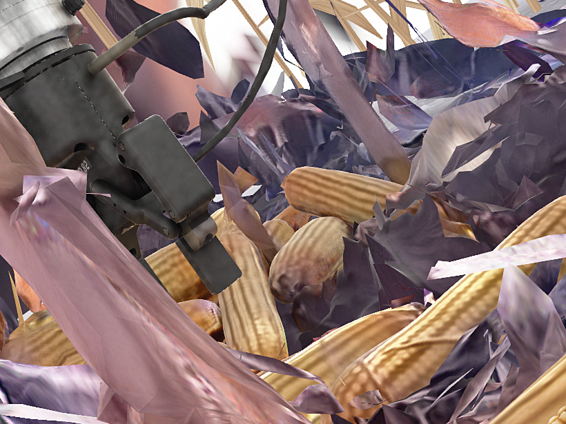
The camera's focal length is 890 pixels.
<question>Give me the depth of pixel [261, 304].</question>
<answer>Approximately 72.7 cm.</answer>
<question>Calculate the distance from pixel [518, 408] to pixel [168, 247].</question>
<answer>Approximately 50.8 cm.</answer>
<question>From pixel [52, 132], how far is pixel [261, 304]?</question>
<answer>Approximately 28.0 cm.</answer>
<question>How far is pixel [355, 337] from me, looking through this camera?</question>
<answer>Approximately 57.8 cm.</answer>
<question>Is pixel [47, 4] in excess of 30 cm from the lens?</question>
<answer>Yes.</answer>
